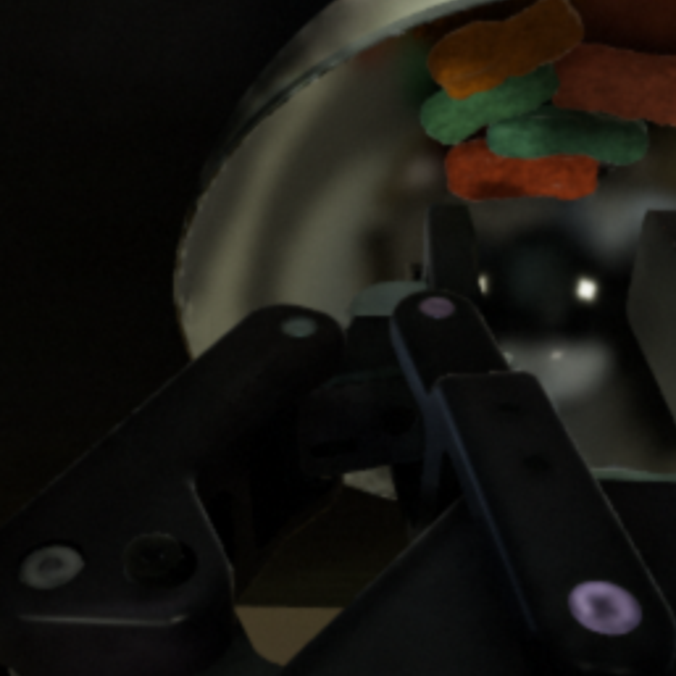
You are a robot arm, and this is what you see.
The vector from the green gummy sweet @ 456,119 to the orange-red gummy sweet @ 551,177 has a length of 2.5 cm.
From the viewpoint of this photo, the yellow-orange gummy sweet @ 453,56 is 16.5 cm away.
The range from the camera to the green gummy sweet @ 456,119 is 18.0 cm.
